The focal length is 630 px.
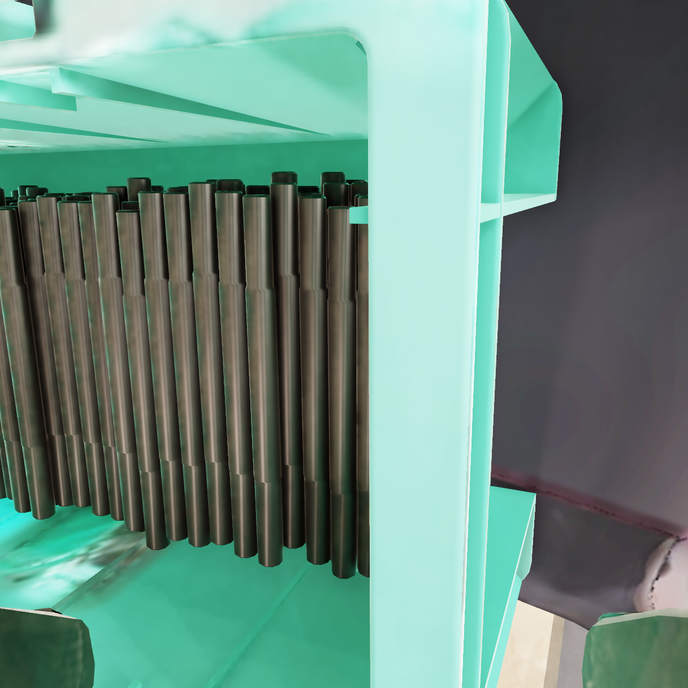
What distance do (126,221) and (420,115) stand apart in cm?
15.8

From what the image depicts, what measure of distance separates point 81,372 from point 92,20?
0.579ft

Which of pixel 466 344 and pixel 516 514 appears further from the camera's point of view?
pixel 516 514

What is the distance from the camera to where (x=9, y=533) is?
0.281 metres

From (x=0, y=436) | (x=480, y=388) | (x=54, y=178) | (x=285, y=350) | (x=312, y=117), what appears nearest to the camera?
(x=480, y=388)

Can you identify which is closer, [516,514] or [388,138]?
[388,138]

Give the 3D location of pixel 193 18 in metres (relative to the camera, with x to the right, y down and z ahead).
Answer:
(-0.025, -0.053, 0.103)

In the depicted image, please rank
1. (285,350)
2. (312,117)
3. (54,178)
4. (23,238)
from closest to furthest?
(312,117)
(285,350)
(23,238)
(54,178)

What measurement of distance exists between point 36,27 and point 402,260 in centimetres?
8.1

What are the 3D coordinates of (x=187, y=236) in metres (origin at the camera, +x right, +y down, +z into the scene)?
(-0.054, -0.037, 0.218)

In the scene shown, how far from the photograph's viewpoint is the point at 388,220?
0.098 metres

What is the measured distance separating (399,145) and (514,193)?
0.148 metres

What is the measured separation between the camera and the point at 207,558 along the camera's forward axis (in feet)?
0.847

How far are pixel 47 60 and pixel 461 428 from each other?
10.0cm

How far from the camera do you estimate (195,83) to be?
0.137 m

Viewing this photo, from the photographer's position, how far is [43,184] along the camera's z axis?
12.44 inches

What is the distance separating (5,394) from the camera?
0.269 m

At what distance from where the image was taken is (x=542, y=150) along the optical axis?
0.223 meters

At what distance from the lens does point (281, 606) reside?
0.751 ft

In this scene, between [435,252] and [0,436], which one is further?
[0,436]

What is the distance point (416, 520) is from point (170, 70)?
0.097 meters

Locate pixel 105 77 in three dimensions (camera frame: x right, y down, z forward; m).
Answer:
(-0.049, -0.055, 0.130)

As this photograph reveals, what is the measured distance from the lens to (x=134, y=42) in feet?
0.355
